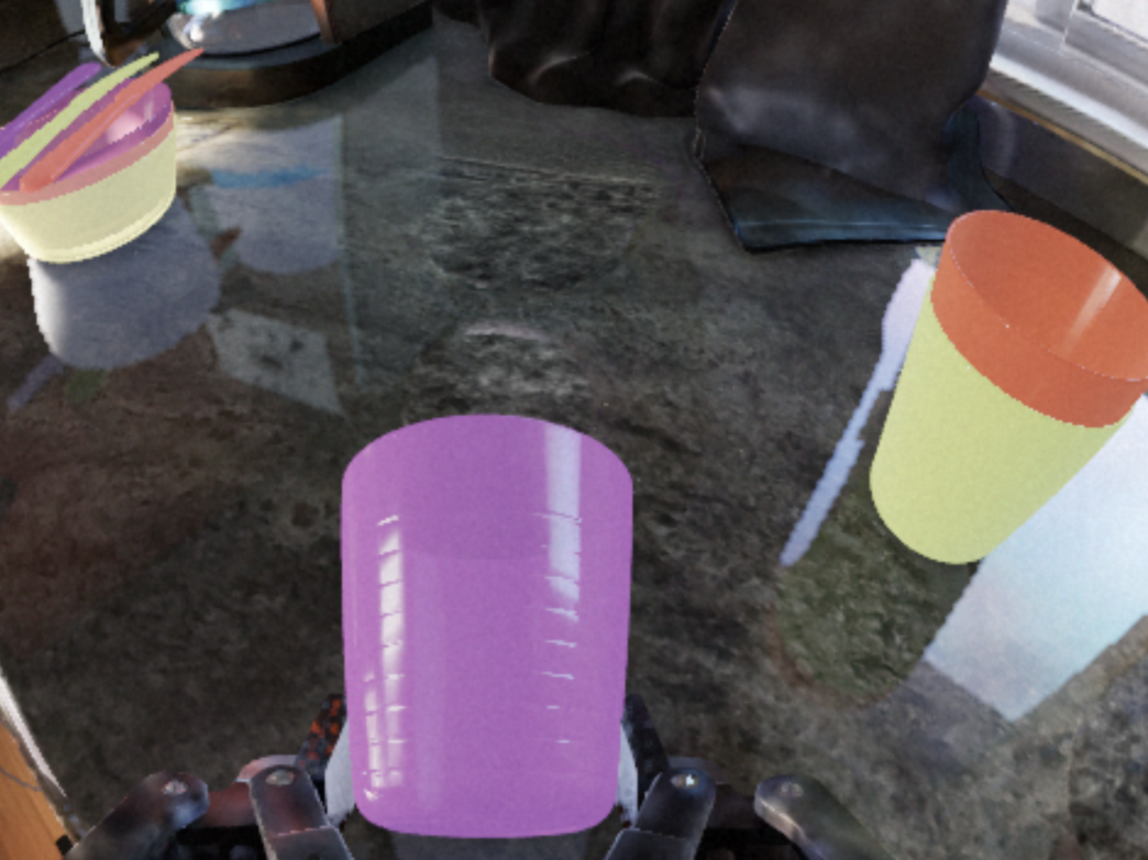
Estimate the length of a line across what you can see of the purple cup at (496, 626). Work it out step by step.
Physical span ≈ 6.3 cm
Edge pixels: (341, 626), (627, 626)
Span in pixels = 627 - 341 = 286 px
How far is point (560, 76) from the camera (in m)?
0.461
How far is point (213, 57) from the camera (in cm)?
49.0
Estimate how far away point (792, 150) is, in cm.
38.8
